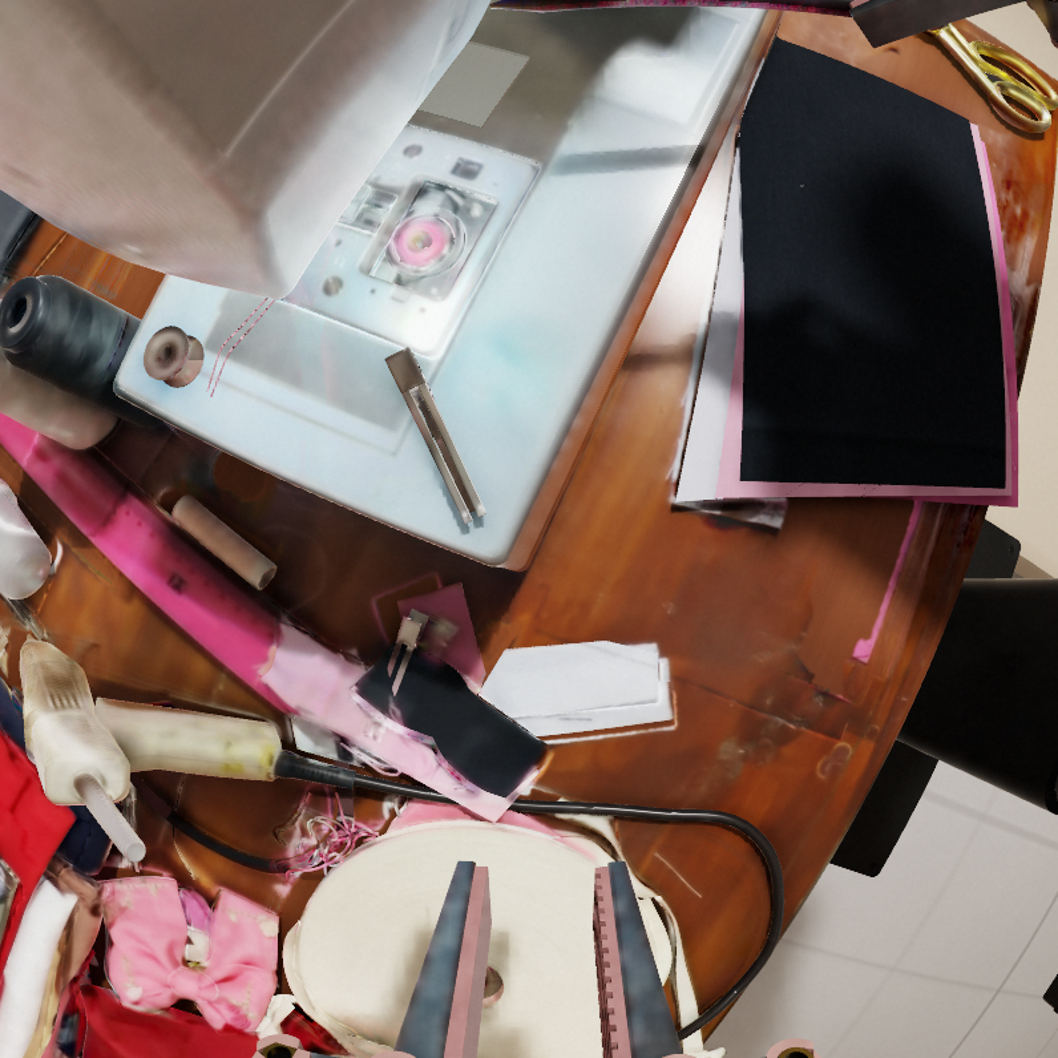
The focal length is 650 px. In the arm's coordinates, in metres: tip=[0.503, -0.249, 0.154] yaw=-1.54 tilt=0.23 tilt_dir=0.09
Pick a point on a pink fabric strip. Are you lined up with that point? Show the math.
Pink fabric strip: pixel (320, 673)
Spot straight below the gripper: (551, 747)
Gap right in the image: about -0.102 m
Gap up in the image: about 0.032 m
Image right, in the arm's axes = (cos(yaw), sin(yaw)) = (cos(-1.54), sin(-1.54)) = (0.031, -1.000)
Image up, in the arm's axes = (-sin(yaw), cos(yaw)) = (1.000, 0.031)
Move = gap right * image right + gap up * image up = -0.102 * (0.031, -1.000) + 0.032 * (1.000, 0.031) = (0.029, 0.103) m
New position = tip + move = (0.503, -0.249) + (0.029, 0.103) = (0.532, -0.146) m
Distance to move = sqrt(0.029^2 + 0.103^2) = 0.107 m
Lined up (within 0.02 m)? 0.107 >= 0.02, so no
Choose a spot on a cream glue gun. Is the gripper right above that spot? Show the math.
Cream glue gun: pixel (121, 744)
Spot straight below the gripper: (551, 747)
Gap right in the image: about -0.174 m
Gap up in the image: about 0.004 m
Image right, in the arm's axes = (cos(yaw), sin(yaw)) = (cos(-1.54), sin(-1.54)) = (0.031, -1.000)
Image up, in the arm's axes = (-sin(yaw), cos(yaw)) = (1.000, 0.031)
Move = gap right * image right + gap up * image up = -0.174 * (0.031, -1.000) + 0.004 * (1.000, 0.031) = (-0.001, 0.174) m
New position = tip + move = (0.503, -0.249) + (-0.001, 0.174) = (0.502, -0.075) m
Distance to move = sqrt((-0.001)^2 + 0.174^2) = 0.174 m
Lined up (within 0.02 m)? 0.174 >= 0.02, so no
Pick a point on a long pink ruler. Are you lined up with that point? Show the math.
Long pink ruler: pixel (162, 548)
Spot straight below the gripper: (551, 747)
Gap right in the image: about -0.190 m
Gap up in the image: about 0.088 m
Image right, in the arm's axes = (cos(yaw), sin(yaw)) = (cos(-1.54), sin(-1.54)) = (0.031, -1.000)
Image up, in the arm's axes = (-sin(yaw), cos(yaw)) = (1.000, 0.031)
Move = gap right * image right + gap up * image up = -0.190 * (0.031, -1.000) + 0.088 * (1.000, 0.031) = (0.082, 0.193) m
New position = tip + move = (0.503, -0.249) + (0.082, 0.193) = (0.585, -0.056) m
Distance to move = sqrt(0.082^2 + 0.193^2) = 0.210 m
Lined up (within 0.02 m)? 0.210 >= 0.02, so no
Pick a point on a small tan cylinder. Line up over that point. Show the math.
Small tan cylinder: pixel (196, 512)
Spot straight below the gripper: (551, 747)
Gap right in the image: about -0.166 m
Gap up in the image: about 0.104 m
Image right, in the arm's axes = (cos(yaw), sin(yaw)) = (cos(-1.54), sin(-1.54)) = (0.031, -1.000)
Image up, in the arm's axes = (-sin(yaw), cos(yaw)) = (1.000, 0.031)
Move = gap right * image right + gap up * image up = -0.166 * (0.031, -1.000) + 0.104 * (1.000, 0.031) = (0.099, 0.169) m
New position = tip + move = (0.503, -0.249) + (0.099, 0.169) = (0.602, -0.080) m
Distance to move = sqrt(0.099^2 + 0.169^2) = 0.196 m
Lined up before moving (within 0.02 m)? 0.196 >= 0.02, so no
